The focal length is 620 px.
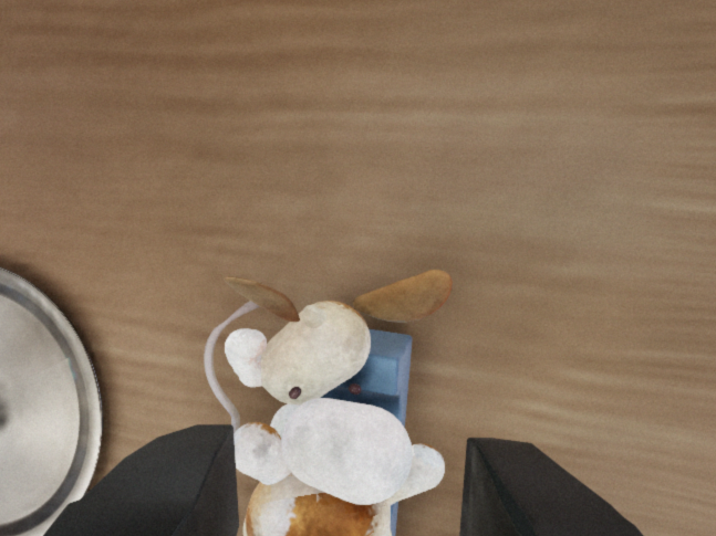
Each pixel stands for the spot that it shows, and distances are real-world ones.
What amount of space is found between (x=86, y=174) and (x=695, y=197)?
175 millimetres

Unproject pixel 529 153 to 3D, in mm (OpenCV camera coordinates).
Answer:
(46, -31, 166)

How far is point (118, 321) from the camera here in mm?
193

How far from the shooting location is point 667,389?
0.534 feet

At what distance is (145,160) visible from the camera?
188 millimetres

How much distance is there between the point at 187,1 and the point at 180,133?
3.9cm

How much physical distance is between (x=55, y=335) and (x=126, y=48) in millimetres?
93

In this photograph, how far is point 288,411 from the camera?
140 millimetres

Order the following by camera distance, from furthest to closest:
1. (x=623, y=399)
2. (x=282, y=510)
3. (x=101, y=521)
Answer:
(x=623, y=399), (x=282, y=510), (x=101, y=521)

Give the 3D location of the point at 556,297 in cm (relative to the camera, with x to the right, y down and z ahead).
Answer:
(5.3, 0.8, 16.7)

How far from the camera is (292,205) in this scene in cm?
18.0

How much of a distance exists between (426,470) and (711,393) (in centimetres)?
8.0

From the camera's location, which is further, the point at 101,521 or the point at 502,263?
the point at 502,263

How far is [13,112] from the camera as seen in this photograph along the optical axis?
19.6cm

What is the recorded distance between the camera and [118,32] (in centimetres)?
18.8

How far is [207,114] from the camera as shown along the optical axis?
0.602 ft

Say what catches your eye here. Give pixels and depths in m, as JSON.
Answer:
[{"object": "white toy", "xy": [300, 525], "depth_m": 0.132}]

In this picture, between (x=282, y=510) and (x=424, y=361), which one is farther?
(x=424, y=361)
